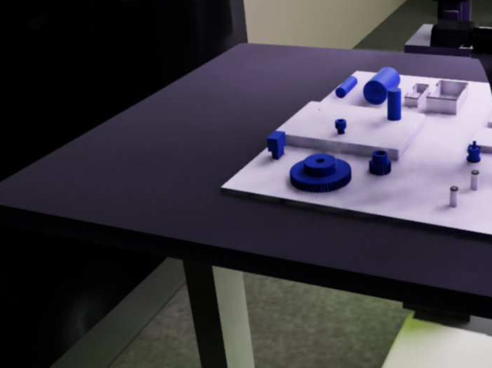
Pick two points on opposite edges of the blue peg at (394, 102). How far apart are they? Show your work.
Real size ≈ 3.9 cm
Opposite edges: (394, 87), (394, 121)
Size in the image = 121 − 87 = 34 px
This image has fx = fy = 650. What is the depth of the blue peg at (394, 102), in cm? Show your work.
Depth = focal length × real size / size in the image = 650 × 3.9 / 34 = 74.6 cm
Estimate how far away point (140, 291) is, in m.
1.911
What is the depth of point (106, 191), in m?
0.674
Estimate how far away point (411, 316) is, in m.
1.350
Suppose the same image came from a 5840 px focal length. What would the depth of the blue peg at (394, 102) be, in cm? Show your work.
Depth = focal length × real size / size in the image = 5840 × 3.9 / 34 = 669.9 cm
